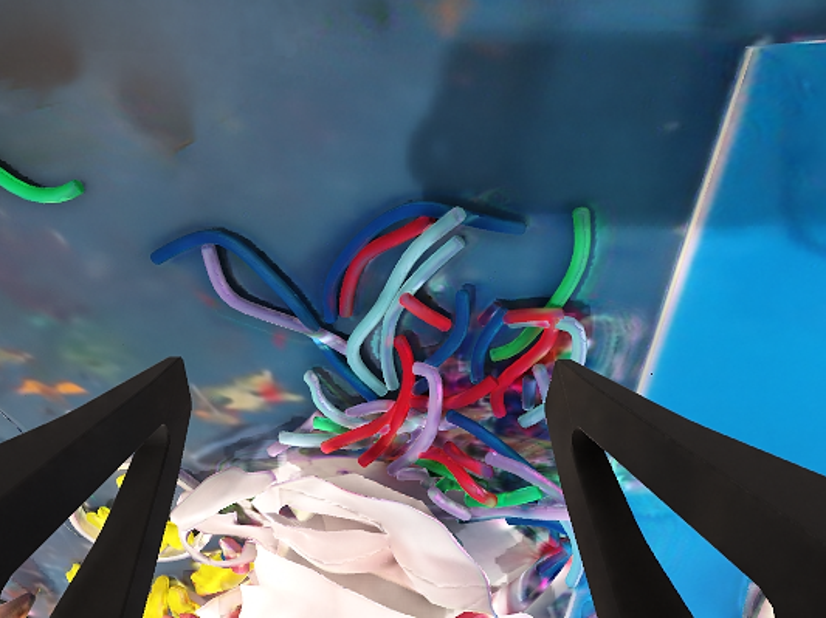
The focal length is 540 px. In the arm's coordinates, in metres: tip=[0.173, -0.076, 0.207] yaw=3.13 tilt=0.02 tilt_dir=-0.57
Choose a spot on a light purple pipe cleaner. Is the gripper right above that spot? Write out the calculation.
Light purple pipe cleaner: pixel (338, 343)
Going straight down, the gripper lands at: (368, 182)
Gap right in the picture: about -0.013 m
Gap up in the picture: about -0.077 m
Picture right, in the arm's axes = (cos(yaw), sin(yaw)) = (cos(3.13), sin(3.13)) = (-1.000, 0.012)
Picture up, in the arm's axes = (-sin(yaw), cos(yaw)) = (-0.012, -1.000)
Move = gap right * picture right + gap up * picture up = -0.013 * (-1.000, 0.012) + (-0.077) * (-0.012, -1.000) = (0.014, 0.077) m
New position = tip + move = (0.173, -0.076) + (0.014, 0.077) = (0.187, 0.001) m
Length of the move = sqrt(0.014^2 + 0.077^2) = 0.078 m
Lined up (within 0.02 m)? 0.078 >= 0.02, so no
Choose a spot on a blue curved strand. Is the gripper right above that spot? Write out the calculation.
Blue curved strand: pixel (382, 225)
Going straight down, the gripper lands at: (368, 182)
Gap right in the picture: about 0.006 m
Gap up in the picture: about -0.017 m
Picture right, in the arm's axes = (cos(yaw), sin(yaw)) = (cos(3.13), sin(3.13)) = (-1.000, 0.012)
Picture up, in the arm's axes = (-sin(yaw), cos(yaw)) = (-0.012, -1.000)
Move = gap right * picture right + gap up * picture up = 0.006 * (-1.000, 0.012) + (-0.017) * (-0.012, -1.000) = (-0.006, 0.017) m
New position = tip + move = (0.173, -0.076) + (-0.006, 0.017) = (0.167, -0.059) m
Length of the move = sqrt((-0.006)^2 + 0.017^2) = 0.018 m
Lined up (within 0.02 m)? 0.018 < 0.02, so yes
